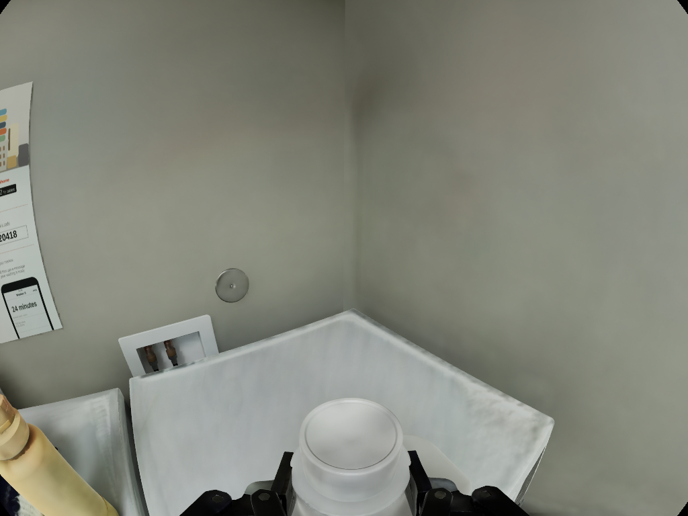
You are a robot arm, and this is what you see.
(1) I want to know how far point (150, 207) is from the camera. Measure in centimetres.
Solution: 59.4 centimetres
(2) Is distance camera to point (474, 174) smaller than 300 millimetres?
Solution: no
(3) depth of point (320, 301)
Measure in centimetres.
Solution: 102.6 centimetres
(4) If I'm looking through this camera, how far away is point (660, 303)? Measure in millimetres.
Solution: 308 millimetres
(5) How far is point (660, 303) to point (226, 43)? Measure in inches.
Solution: 45.5 inches
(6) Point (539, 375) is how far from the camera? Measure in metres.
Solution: 0.541 metres
